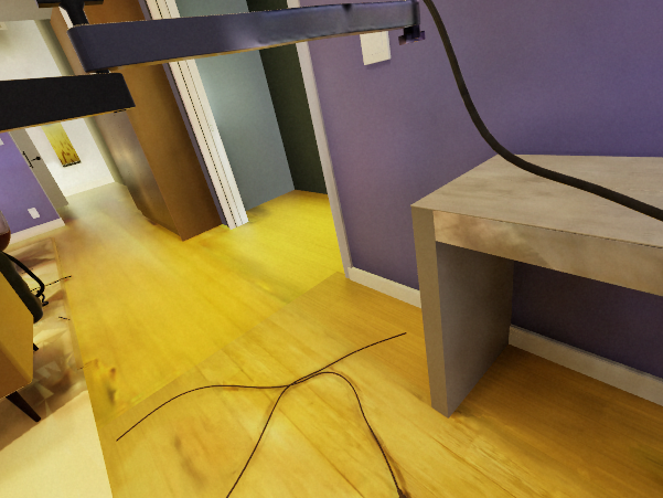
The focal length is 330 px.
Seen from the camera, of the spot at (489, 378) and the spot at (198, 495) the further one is the spot at (489, 378).
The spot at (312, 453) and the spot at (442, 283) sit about 71.6 centimetres from each other.
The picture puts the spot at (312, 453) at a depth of 110.3 centimetres.
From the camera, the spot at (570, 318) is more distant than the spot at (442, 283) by 23.8 centimetres.
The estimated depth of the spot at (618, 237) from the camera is 53.4 centimetres.
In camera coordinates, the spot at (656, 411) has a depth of 101.2 centimetres.
